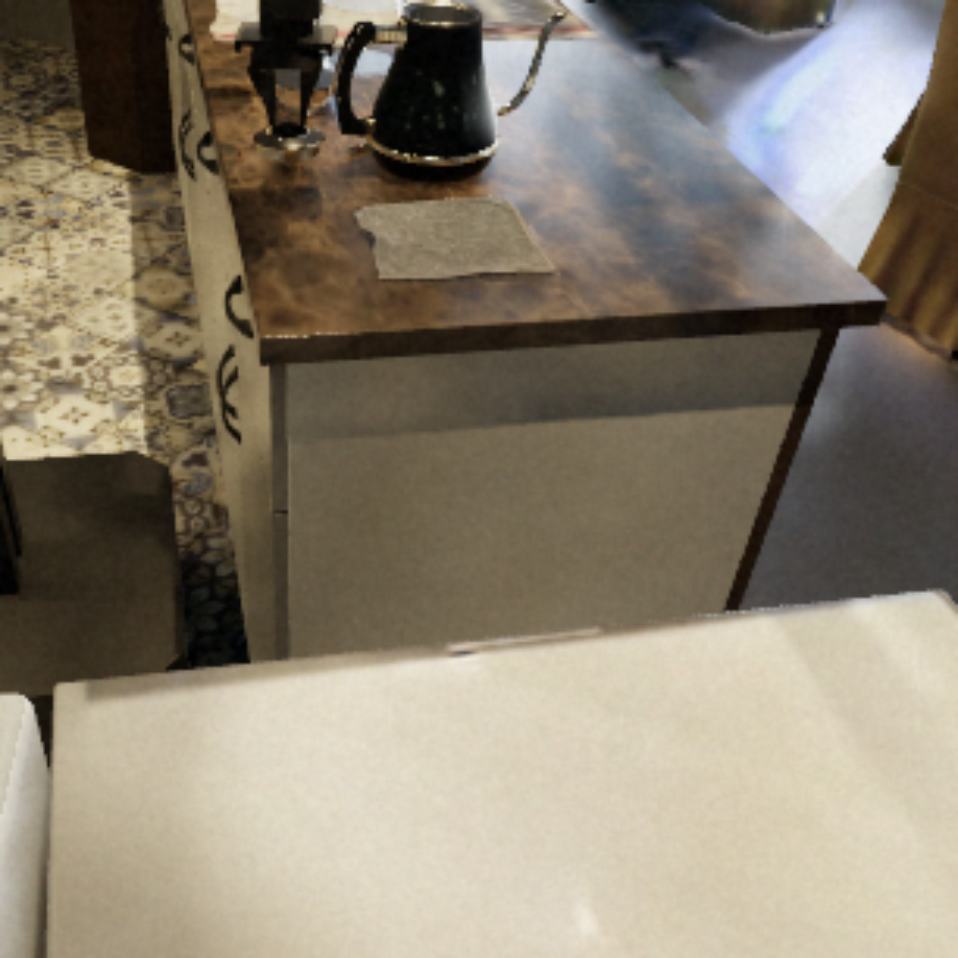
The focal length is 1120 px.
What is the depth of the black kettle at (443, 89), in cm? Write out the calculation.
Actual size ≈ 20.5 cm
Endpoints: (433, 184), (454, 3)
Size in the image = √((454 − 433)² + (184 − 3)²) = 182 px
Depth = focal length × actual size ÷ size in the image = 1120 × 20.5 ÷ 182 = 126.2 cm
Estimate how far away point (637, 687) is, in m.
0.940
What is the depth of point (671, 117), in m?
1.511
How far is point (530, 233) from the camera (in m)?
1.234
